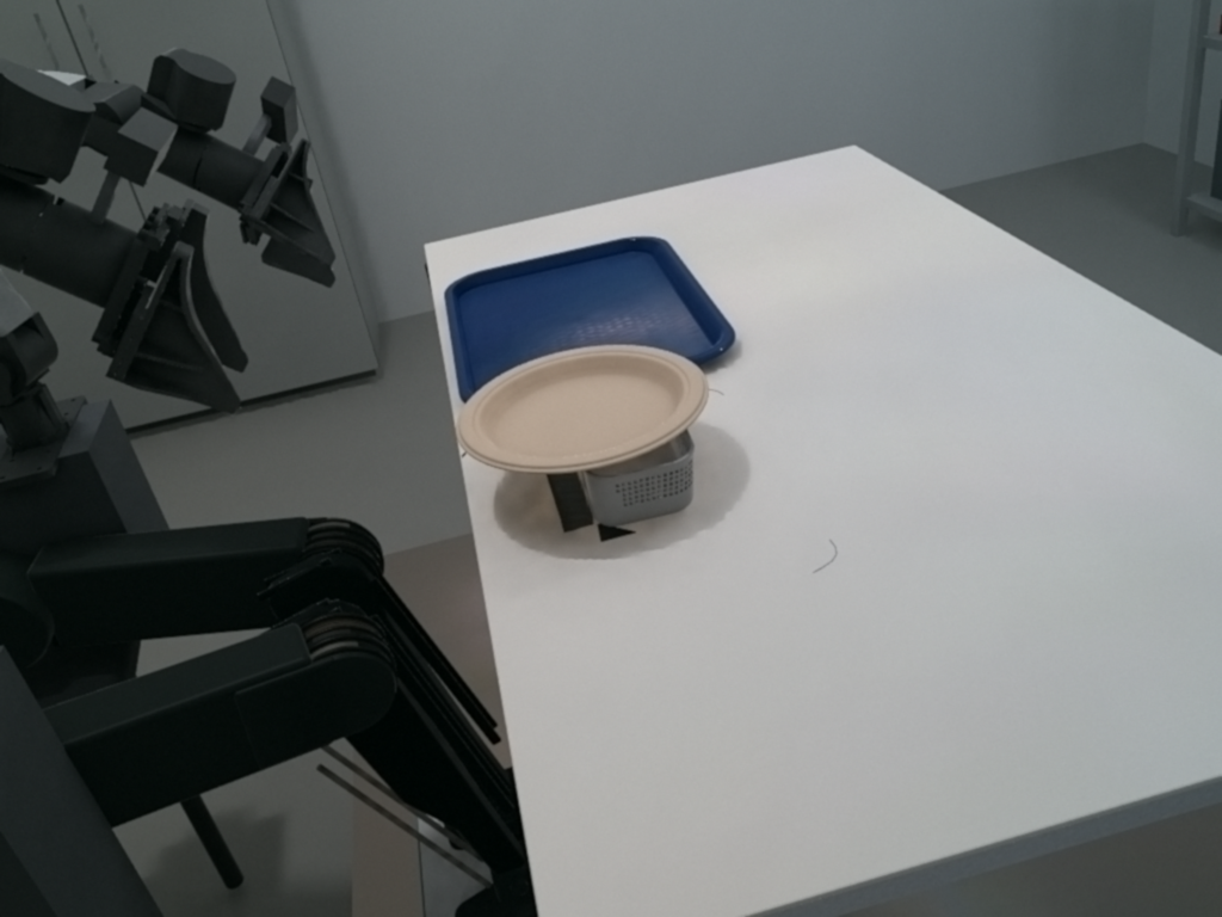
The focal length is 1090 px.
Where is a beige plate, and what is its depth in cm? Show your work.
Position in the image: (562, 407)
Edges: (456, 434), (707, 384)
Size in the image = √((707 − 456)² + (434 − 384)²) = 256 px
True size ≈ 22.3 cm
Distance = focal length × true size / size in the image = 1090 × 22.3 / 256 = 94.9 cm
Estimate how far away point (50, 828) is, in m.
0.93
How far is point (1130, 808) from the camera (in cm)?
60.8
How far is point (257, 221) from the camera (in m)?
1.03
